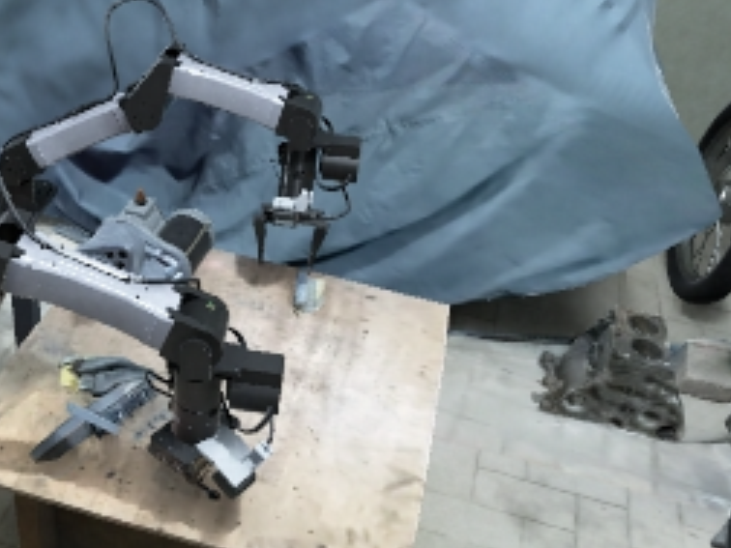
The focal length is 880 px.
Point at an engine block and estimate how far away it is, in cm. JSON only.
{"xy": [633, 378], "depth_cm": 196.8}
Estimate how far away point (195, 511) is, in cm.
115.2
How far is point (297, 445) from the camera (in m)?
1.259
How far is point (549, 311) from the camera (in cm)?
238.5
